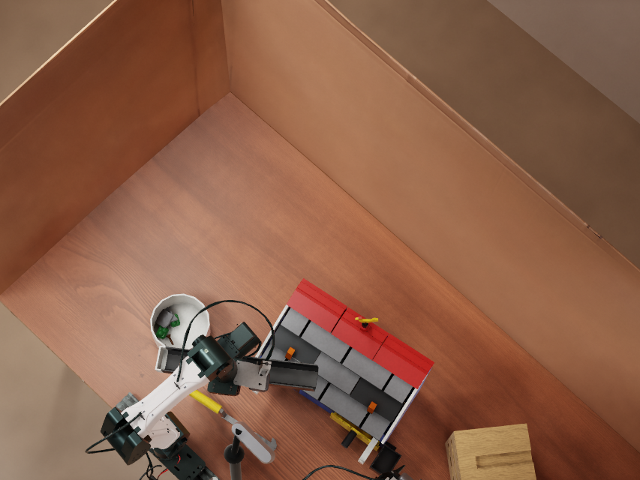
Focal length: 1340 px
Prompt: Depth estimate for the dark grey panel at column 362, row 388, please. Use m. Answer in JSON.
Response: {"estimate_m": 3.1}

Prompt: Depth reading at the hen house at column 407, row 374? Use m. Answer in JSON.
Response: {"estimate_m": 3.0}

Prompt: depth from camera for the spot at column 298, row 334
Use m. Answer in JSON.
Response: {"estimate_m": 3.1}

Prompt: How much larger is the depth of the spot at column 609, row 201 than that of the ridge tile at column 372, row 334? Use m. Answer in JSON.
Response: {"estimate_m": 1.2}

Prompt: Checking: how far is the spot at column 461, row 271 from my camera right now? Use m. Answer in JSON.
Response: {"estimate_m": 3.2}

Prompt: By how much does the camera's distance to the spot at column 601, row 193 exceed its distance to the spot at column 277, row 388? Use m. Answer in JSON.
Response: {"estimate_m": 1.0}

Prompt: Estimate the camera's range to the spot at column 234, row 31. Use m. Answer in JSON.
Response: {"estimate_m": 3.2}

